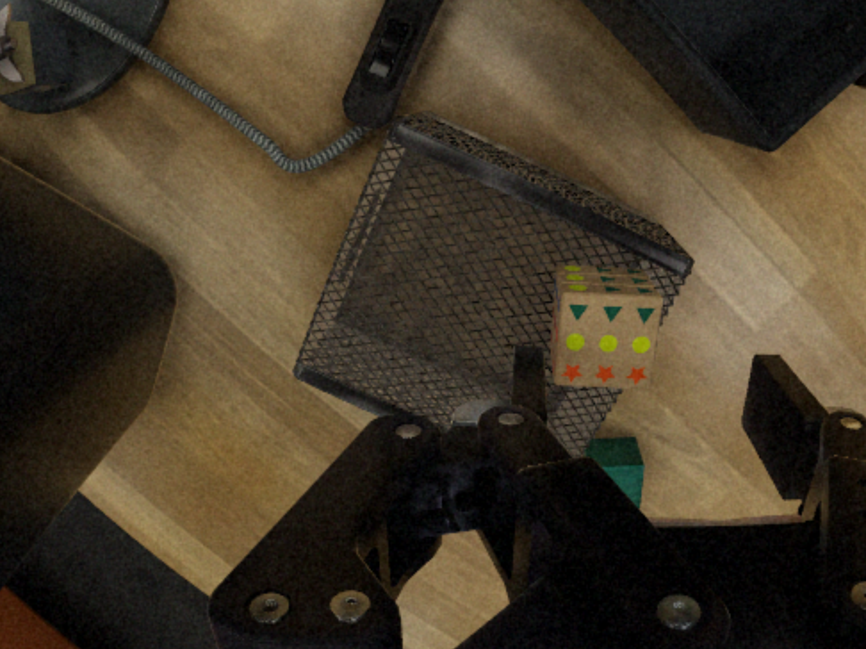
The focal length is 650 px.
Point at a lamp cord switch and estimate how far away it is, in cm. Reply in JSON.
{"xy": [394, 25], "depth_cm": 22.5}
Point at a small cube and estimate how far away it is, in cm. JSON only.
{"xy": [590, 348], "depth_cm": 18.5}
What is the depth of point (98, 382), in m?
0.21
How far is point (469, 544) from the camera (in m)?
0.32
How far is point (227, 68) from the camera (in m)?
0.26
